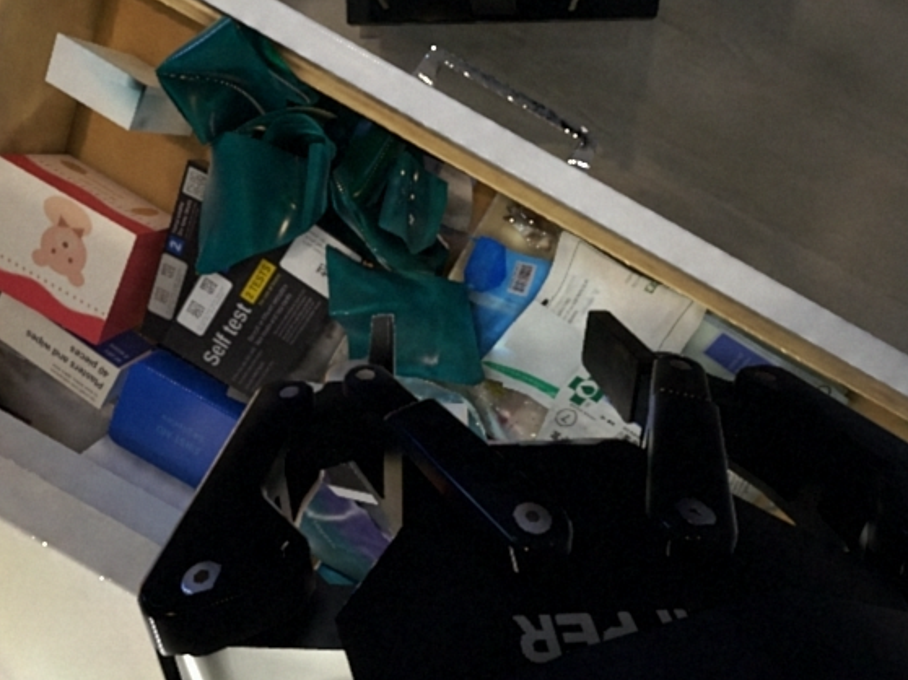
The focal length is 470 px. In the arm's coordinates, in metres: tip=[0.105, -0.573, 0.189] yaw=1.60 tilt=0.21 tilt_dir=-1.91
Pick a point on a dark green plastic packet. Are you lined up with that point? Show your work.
Dark green plastic packet: at (332, 161)
Where the gripper would land: (488, 229)
Gap right in the picture ≈ -0.125 m
Gap up in the picture ≈ 0.055 m
Picture right, in the arm's axes = (cos(yaw), sin(yaw)) = (cos(1.60), sin(1.60)) = (-0.029, 1.000)
Picture up, in the arm's axes = (-sin(yaw), cos(yaw)) = (-1.000, -0.029)
Move = gap right · picture right + gap up · picture up = -0.125 · (-0.029, 1.000) + 0.055 · (-1.000, -0.029) = (-0.051, -0.127) m
New position = tip + move = (0.105, -0.573) + (-0.051, -0.127) = (0.054, -0.700) m
Length of the move = √((-0.051)² + (-0.127)²) = 0.137 m
Lined up (within 0.02 m)? 0.137 ≥ 0.02, so no
